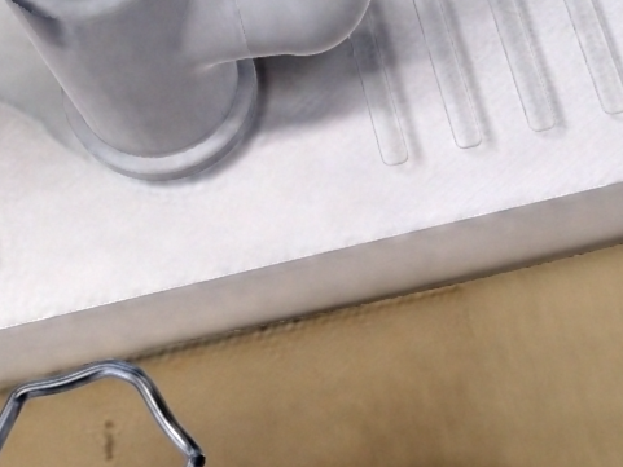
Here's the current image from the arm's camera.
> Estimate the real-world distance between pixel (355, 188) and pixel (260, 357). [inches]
~4 inches
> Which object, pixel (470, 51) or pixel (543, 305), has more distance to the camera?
Pixel (543, 305)
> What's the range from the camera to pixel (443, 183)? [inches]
~8 inches
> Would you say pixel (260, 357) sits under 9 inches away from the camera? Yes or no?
No
